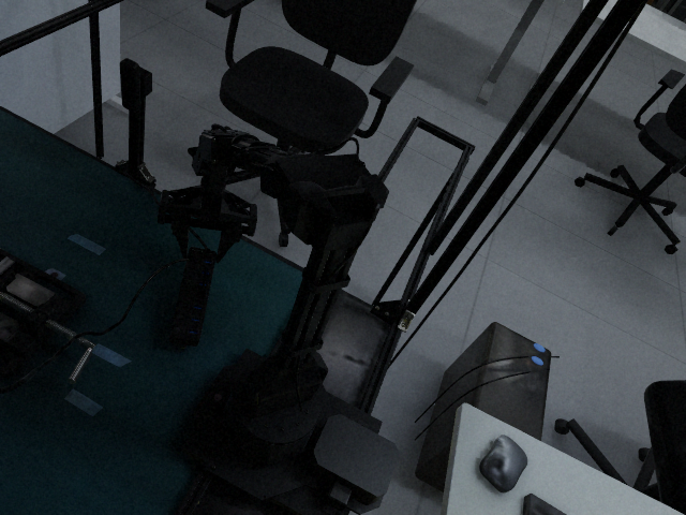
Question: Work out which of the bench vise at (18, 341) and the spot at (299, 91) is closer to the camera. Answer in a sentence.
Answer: Of the two, the bench vise at (18, 341) and the spot at (299, 91), the one nearest the camera is the bench vise at (18, 341).

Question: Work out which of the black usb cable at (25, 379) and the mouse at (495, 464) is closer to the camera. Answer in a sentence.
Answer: Of the two, the black usb cable at (25, 379) and the mouse at (495, 464), the one nearest the camera is the black usb cable.

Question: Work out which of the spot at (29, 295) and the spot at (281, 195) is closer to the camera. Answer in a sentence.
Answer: Of the two, the spot at (29, 295) and the spot at (281, 195), the one nearest the camera is the spot at (281, 195).

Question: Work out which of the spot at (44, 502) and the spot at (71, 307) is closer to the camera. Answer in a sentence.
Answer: Of the two, the spot at (44, 502) and the spot at (71, 307), the one nearest the camera is the spot at (44, 502).

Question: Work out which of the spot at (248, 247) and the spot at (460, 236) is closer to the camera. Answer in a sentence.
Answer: Of the two, the spot at (248, 247) and the spot at (460, 236), the one nearest the camera is the spot at (460, 236).

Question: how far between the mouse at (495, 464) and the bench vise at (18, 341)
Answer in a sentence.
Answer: distance from the mouse at (495, 464) to the bench vise at (18, 341) is roughly 29.8 inches

